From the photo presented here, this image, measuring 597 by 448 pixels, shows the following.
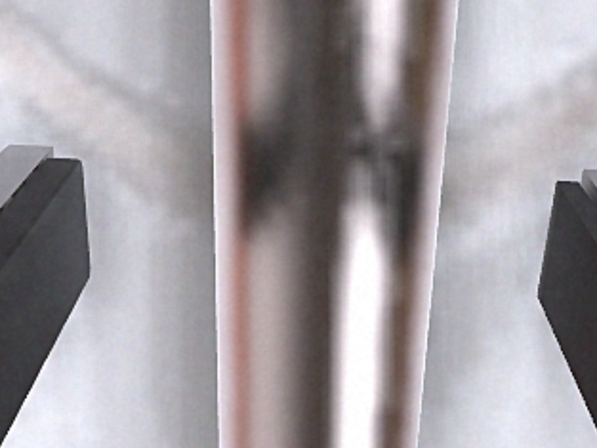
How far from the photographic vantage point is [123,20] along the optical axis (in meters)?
0.096

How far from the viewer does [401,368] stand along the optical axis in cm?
8.5

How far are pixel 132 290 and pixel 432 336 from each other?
36 millimetres

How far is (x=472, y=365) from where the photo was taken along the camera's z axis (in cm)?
10.6

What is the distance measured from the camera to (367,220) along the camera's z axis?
0.076 m

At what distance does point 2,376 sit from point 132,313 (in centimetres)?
4.2

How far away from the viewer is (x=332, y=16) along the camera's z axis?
0.069 meters

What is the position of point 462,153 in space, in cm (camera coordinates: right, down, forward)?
(1.8, -0.8, 9.9)

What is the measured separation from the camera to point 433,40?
0.073 m

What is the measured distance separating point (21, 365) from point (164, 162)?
0.037 metres

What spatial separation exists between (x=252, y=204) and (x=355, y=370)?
1.8cm

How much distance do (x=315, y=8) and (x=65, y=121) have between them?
3.8 cm

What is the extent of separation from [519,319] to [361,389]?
0.029 meters

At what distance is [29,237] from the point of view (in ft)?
0.220

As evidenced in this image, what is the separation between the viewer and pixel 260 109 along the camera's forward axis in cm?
7.4

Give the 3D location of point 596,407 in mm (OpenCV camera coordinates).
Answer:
(23, 14, 67)

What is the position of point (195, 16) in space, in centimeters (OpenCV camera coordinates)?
(-1.1, -2.2, 9.5)

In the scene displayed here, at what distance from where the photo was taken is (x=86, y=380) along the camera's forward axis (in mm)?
109
